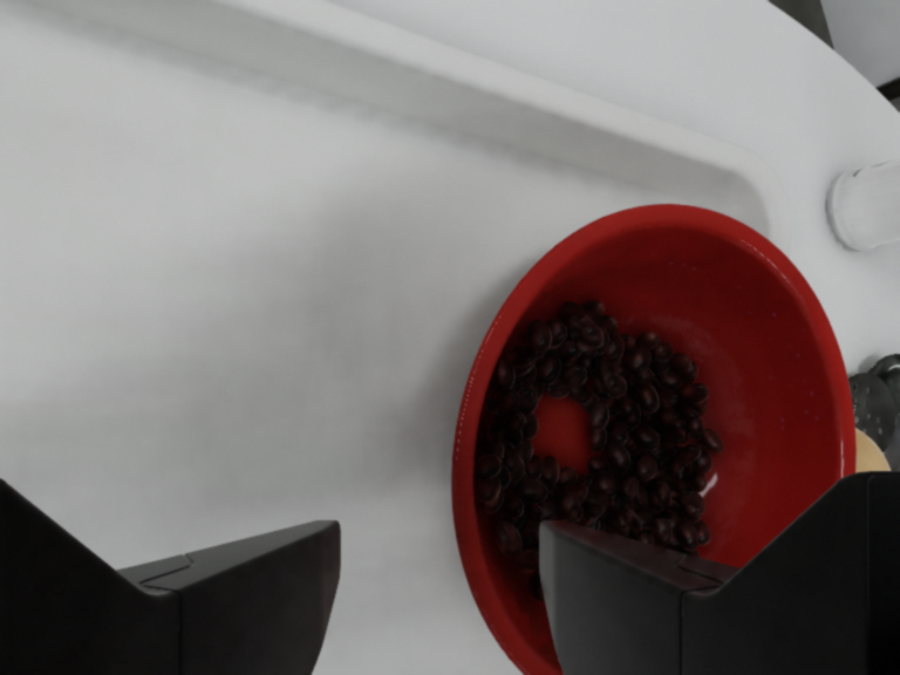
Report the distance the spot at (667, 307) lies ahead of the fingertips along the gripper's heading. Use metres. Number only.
0.123

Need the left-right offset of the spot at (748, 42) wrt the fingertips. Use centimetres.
15.2 right

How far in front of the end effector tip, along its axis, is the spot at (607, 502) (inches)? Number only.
4.7

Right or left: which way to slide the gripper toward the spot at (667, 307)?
right

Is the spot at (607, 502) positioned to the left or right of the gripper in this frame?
right

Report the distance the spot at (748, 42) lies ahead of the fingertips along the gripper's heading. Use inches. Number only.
6.9

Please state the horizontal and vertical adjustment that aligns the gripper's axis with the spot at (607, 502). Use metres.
0.065 right and 0.025 down

